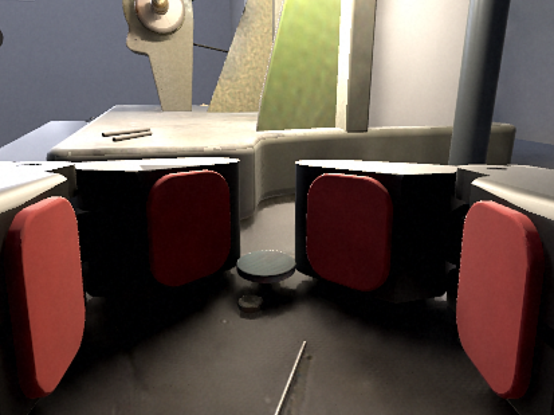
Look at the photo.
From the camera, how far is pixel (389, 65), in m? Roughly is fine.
Depth: 0.27 m.
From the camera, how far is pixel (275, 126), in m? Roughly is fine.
Depth: 0.25 m.
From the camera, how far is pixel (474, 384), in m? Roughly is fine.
Depth: 0.10 m.
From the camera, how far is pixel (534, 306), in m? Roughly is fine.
Depth: 0.06 m.
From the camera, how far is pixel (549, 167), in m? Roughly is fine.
Depth: 0.36 m.
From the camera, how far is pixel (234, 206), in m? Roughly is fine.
Depth: 0.14 m.
